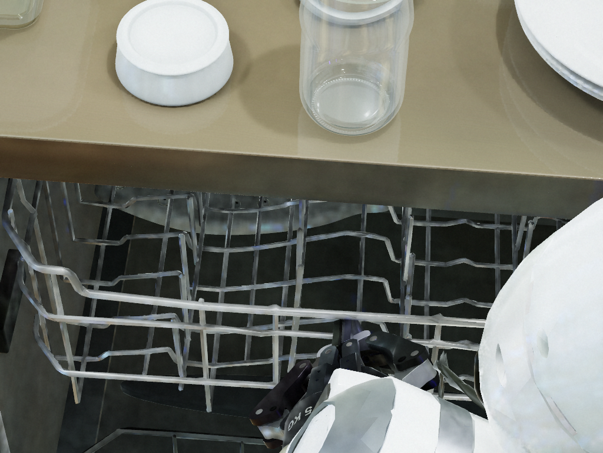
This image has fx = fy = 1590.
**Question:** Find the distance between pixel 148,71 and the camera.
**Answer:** about 951 mm

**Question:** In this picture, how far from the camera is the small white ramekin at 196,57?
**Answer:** about 960 mm

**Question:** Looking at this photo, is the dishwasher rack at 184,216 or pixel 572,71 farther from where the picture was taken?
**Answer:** the dishwasher rack at 184,216

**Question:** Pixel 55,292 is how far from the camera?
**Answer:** about 1104 mm

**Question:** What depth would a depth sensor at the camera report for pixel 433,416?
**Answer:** about 799 mm

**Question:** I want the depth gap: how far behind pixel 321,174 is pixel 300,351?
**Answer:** about 828 mm

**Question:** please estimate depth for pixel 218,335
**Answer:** about 1265 mm

